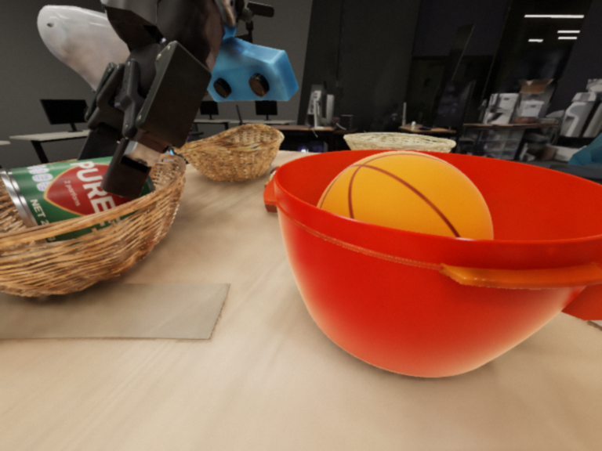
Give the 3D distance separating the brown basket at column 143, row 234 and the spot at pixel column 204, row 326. Looks like 8.2 cm.
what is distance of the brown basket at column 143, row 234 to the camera About 16.9 cm.
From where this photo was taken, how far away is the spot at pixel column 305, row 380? Around 11.0 cm.
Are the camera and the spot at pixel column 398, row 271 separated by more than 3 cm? yes
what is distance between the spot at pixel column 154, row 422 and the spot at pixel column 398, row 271 About 10.9 cm.
